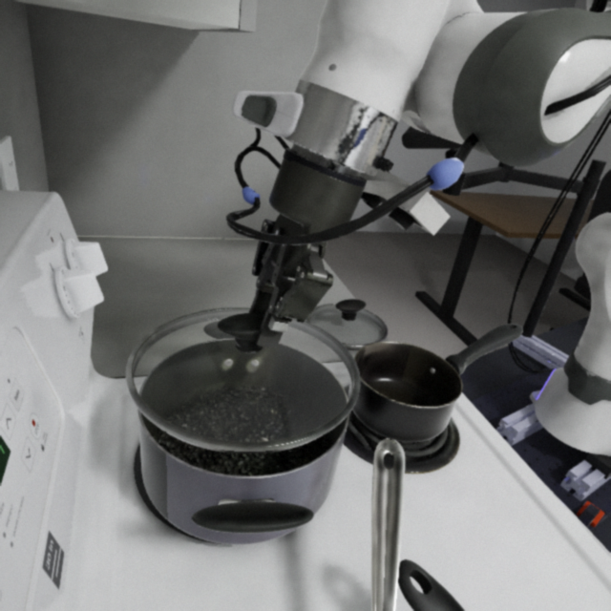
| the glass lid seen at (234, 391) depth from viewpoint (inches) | 16 |
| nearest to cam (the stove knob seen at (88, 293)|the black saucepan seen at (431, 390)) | stove knob |
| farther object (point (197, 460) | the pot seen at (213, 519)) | point (197, 460) |
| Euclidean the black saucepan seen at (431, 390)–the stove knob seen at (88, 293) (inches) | 20 |
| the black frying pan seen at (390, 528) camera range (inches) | 16 |
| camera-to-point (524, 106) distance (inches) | 12 |
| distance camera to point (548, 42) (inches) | 11 |
